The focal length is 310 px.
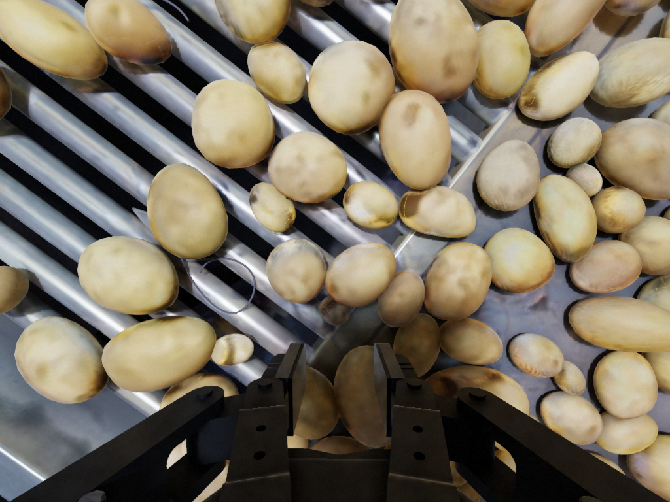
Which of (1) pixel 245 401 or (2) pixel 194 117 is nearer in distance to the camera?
(1) pixel 245 401

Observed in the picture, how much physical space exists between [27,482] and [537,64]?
1.279 ft

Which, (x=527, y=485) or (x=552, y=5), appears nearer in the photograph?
(x=527, y=485)

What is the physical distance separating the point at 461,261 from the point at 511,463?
136 mm

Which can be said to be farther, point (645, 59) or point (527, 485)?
point (645, 59)

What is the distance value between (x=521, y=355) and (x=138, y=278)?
0.237 meters

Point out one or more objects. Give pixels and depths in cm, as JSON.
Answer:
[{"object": "pale beige potato", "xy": [569, 418], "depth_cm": 20.0}]

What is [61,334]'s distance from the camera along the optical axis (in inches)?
7.61

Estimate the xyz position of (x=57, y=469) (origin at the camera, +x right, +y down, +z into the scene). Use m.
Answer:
(-0.160, 0.126, 0.181)

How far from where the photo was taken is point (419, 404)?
94 millimetres

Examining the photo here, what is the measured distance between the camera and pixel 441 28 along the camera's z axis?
0.160 metres

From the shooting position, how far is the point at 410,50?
0.550 feet

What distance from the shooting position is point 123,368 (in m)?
0.184

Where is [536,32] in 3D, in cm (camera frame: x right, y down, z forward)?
(11.4, -12.3, 17.7)

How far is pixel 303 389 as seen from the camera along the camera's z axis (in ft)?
0.468

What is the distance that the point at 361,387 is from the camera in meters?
0.184

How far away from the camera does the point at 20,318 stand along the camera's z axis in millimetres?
218

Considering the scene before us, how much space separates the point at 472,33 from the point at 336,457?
0.200 meters
